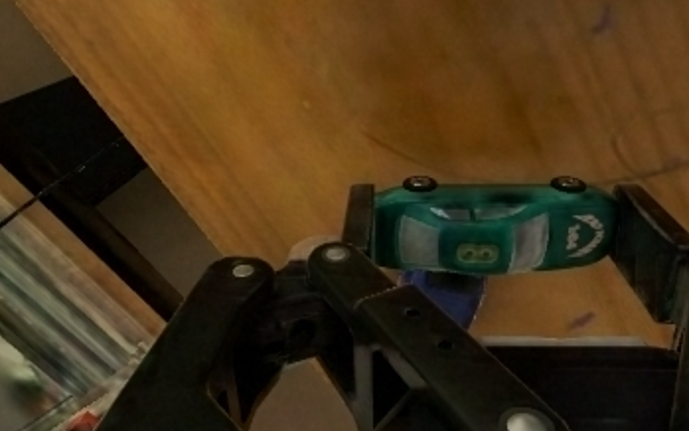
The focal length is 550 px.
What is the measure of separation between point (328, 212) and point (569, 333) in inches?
4.35

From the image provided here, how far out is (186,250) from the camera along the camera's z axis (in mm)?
1329

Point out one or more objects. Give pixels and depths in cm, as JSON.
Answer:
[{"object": "teal toy car", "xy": [502, 218], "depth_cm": 14.0}]

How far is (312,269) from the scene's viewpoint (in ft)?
0.374

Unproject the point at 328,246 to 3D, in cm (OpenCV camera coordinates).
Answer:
(-0.3, 0.6, 11.9)

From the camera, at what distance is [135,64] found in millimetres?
189

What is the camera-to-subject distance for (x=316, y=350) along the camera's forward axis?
0.121 m

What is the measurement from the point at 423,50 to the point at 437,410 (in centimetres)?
13.0

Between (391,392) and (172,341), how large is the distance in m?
0.039

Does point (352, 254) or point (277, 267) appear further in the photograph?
point (277, 267)

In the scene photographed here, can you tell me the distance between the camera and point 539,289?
215 millimetres

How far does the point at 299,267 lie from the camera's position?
124 millimetres

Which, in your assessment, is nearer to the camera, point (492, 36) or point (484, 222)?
point (484, 222)

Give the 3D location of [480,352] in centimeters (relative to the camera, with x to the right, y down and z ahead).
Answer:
(2.0, 2.0, 8.1)

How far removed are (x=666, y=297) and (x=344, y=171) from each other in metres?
0.112

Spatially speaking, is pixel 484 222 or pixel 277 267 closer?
pixel 484 222

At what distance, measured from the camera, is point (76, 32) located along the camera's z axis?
18.6 cm

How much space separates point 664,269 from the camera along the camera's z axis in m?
0.124
